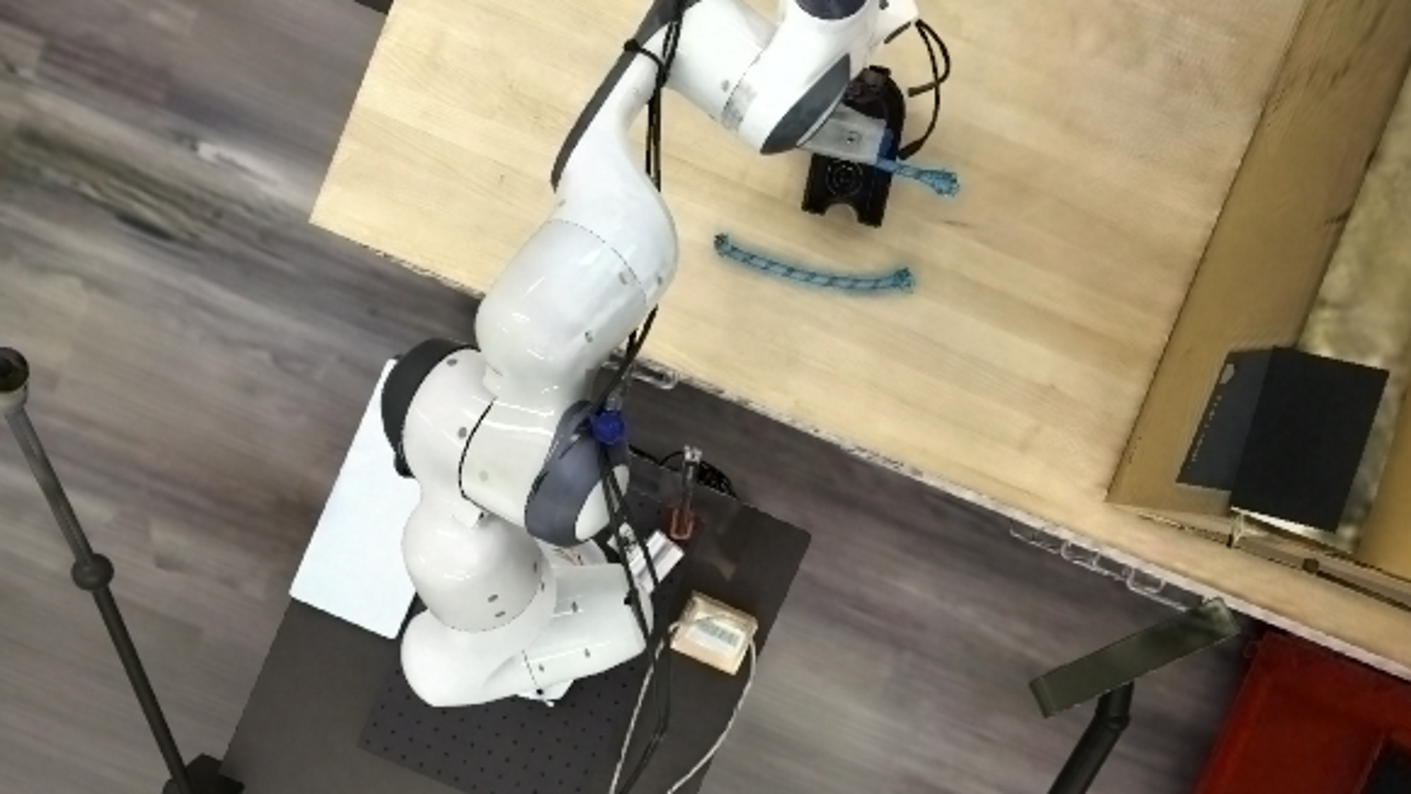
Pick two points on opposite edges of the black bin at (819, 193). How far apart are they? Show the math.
Real size ≈ 10.0 cm
Edge pixels: (806, 181), (885, 199)
Size in the image = √((885 - 806)² + (199 - 181)²) = 81 px
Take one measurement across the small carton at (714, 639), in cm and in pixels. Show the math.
Real size ≈ 9.1 cm
Edge pixels: (680, 625), (745, 653)
Size in the image = √((745 - 680)² + (653 - 625)²) = 71 px
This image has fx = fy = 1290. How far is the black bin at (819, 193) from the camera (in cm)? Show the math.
Distance = focal length · real size / size in the image = 1290 · 10.0 / 81 = 159.3 cm
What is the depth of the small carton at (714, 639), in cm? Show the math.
Distance = focal length · real size / size in the image = 1290 · 9.1 / 71 = 165.3 cm
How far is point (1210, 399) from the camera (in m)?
1.393
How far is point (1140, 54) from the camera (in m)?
1.553
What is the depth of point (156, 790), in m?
2.432
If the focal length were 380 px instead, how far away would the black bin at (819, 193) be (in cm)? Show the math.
Distance = focal length · real size / size in the image = 380 · 10.0 / 81 = 46.9 cm
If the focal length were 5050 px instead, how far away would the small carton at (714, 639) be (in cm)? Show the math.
Distance = focal length · real size / size in the image = 5050 · 9.1 / 71 = 647.3 cm
